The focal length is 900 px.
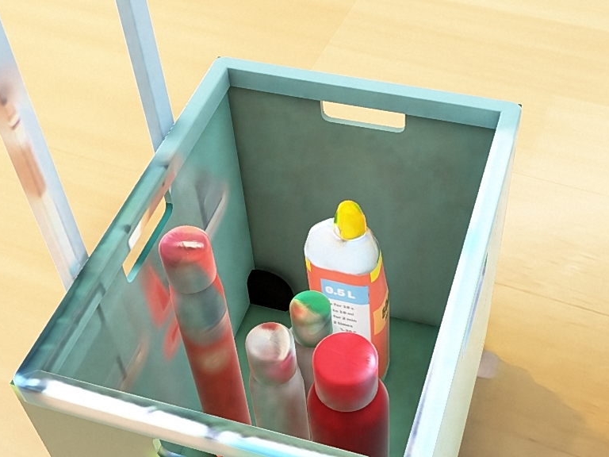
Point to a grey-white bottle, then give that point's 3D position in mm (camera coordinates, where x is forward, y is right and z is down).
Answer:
[281, 405], at (830, -21, 163)

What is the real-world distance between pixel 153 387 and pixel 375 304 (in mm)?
233

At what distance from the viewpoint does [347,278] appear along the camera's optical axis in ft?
2.865

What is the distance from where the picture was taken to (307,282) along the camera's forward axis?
1072mm

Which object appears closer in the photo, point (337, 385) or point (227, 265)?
point (337, 385)

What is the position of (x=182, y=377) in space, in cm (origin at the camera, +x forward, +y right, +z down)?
(92.5, -12.5, 15.3)

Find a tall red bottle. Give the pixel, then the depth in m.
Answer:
(207, 351), 0.796 m

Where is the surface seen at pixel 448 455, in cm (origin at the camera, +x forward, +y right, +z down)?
(77.2, 12.4, 19.6)

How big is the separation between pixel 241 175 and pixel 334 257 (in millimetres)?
166

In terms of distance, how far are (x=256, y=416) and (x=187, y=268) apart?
222 millimetres

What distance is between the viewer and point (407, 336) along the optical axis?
104.7cm

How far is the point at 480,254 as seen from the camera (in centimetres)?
67.5

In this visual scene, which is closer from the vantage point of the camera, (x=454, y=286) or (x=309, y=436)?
(x=454, y=286)

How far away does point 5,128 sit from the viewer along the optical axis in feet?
1.892

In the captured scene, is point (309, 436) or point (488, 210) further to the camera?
point (309, 436)

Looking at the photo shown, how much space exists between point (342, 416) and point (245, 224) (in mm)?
339

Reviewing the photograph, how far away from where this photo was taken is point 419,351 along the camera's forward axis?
3.384ft

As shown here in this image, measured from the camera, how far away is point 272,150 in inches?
36.46

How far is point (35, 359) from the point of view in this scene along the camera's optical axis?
2.085 feet
